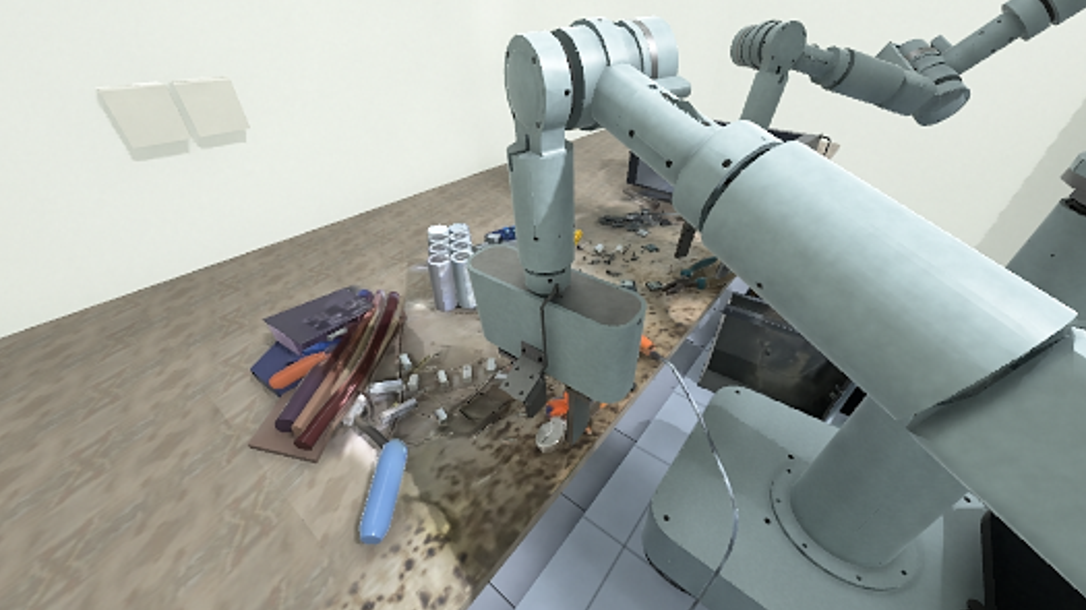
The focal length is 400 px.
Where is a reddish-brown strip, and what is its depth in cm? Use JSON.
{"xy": [282, 433], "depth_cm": 45.3}
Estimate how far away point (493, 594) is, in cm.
100.2
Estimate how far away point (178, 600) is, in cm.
33.1
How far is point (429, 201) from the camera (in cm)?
102.6
